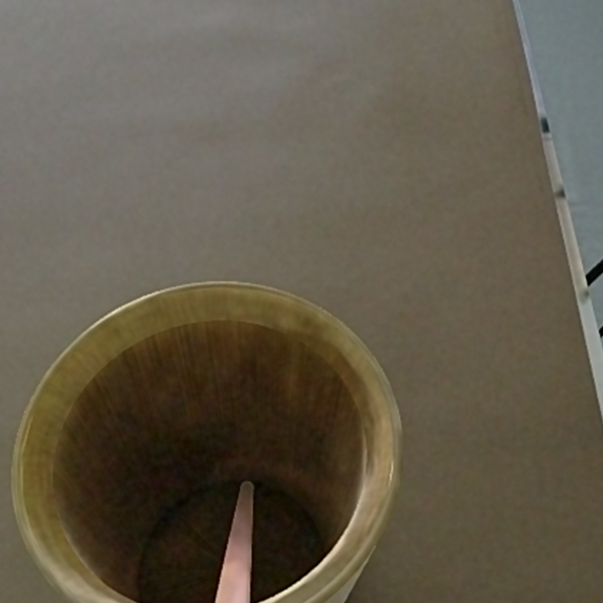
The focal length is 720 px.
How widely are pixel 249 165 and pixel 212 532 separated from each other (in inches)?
7.48

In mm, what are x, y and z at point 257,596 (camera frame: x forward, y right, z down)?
(235, -15, 102)

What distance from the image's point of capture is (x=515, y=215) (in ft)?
1.18

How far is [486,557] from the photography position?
0.26 metres

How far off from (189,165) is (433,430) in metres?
0.18

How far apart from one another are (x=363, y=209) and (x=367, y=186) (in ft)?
0.05

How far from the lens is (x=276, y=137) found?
1.244ft

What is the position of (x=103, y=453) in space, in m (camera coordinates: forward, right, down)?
(0.181, -0.052, 0.040)

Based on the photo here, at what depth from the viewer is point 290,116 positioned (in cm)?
38.8

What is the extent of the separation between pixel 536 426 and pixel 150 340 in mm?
188

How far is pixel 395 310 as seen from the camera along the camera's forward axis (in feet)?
1.07

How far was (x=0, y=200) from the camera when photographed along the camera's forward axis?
1.150ft

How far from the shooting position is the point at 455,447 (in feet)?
0.95

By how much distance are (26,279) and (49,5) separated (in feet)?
0.59

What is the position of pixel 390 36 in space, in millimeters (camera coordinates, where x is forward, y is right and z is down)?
(423, 46, -136)

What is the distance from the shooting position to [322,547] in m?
0.24

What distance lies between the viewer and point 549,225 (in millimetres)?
356
